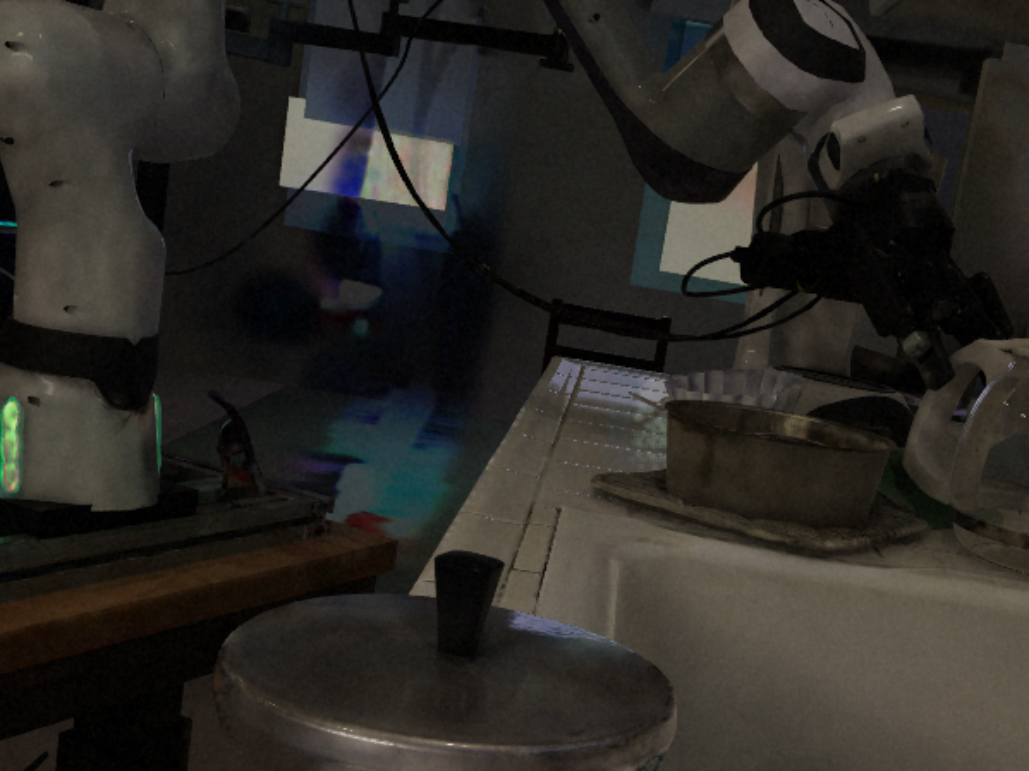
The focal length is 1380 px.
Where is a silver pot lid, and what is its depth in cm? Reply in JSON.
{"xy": [322, 715], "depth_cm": 40.3}
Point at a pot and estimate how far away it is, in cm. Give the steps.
Location: (768, 486)
Edges: (666, 450), (879, 482)
Apparent size = sqrt((879 - 666)^2 + (482 - 450)^2) = 215 px
Physical size ≈ 14.2 cm
Distance from the camera = focal length * physical size / apparent size = 1380 * 14.2 / 215 = 91.1 cm
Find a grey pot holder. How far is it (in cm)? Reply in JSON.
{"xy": [655, 495], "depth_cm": 89.4}
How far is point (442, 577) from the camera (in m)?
0.458
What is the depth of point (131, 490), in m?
1.135
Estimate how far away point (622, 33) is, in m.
1.056
